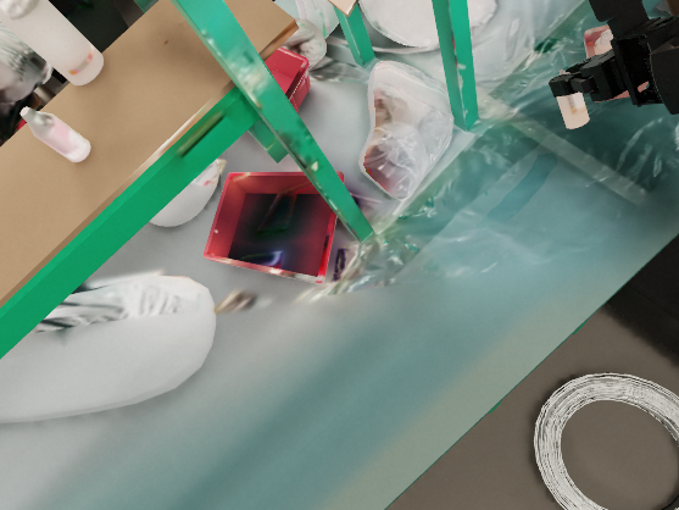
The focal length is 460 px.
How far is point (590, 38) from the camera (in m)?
0.922
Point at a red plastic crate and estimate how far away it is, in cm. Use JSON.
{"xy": [291, 212], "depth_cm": 112.0}
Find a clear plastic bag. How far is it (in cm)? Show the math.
Position in the image: (408, 95)
Edges: (398, 200), (415, 68)
Span in the image = √((415 − 398)² + (200 − 68)²) = 133 px
Actual span ≈ 30.3 cm
Depth = focal length × actual span ÷ span in the image = 460 × 30.3 ÷ 133 = 104.8 cm
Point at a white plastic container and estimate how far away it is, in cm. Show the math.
Position in the image: (57, 50)
Edges: (17, 35), (48, 0)
Span in the image = √((48 − 17)² + (35 − 0)²) = 47 px
Actual span ≈ 6.5 cm
Depth = focal length × actual span ÷ span in the image = 460 × 6.5 ÷ 47 = 63.6 cm
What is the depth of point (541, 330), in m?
0.836
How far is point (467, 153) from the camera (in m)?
1.018
